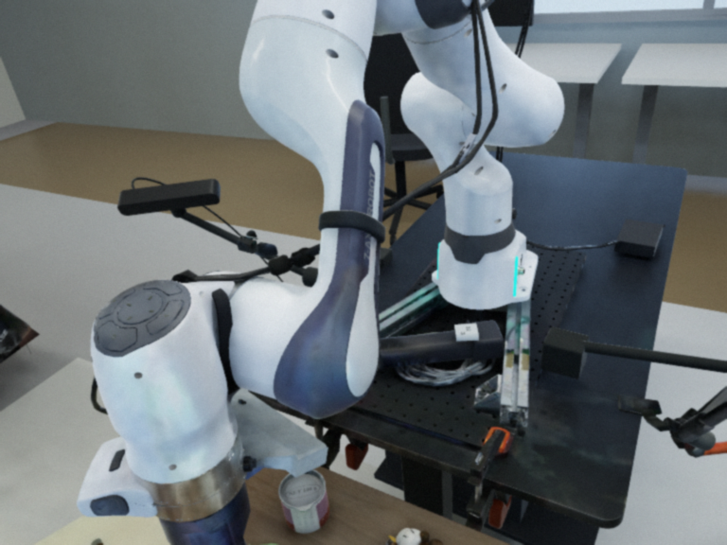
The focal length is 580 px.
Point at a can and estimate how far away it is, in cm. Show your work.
Pixel: (302, 526)
Opposite edges: (285, 520), (329, 507)
Size in pixels = √((329 − 285)² + (520 − 507)²) = 46 px
Physical size ≈ 6.1 cm
Distance = focal length × physical size / size in pixels = 580 × 6.1 / 46 = 76.9 cm
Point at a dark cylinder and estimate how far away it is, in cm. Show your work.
Pixel: (481, 335)
Opposite edges: (380, 368), (503, 342)
Size in pixels = √((503 − 380)² + (368 − 342)²) = 126 px
Physical size ≈ 20.5 cm
Distance = focal length × physical size / size in pixels = 580 × 20.5 / 126 = 94.4 cm
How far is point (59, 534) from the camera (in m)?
0.698
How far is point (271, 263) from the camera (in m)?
0.485
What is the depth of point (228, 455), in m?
0.453
